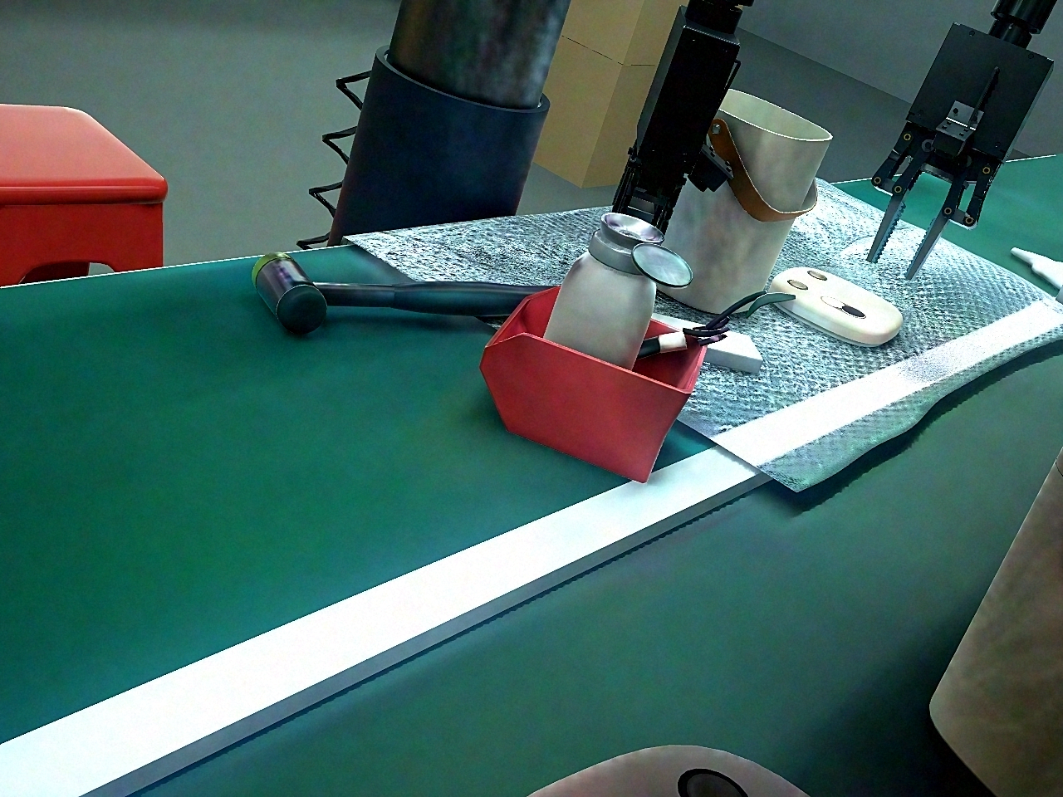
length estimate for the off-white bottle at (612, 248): 6.1 centimeters
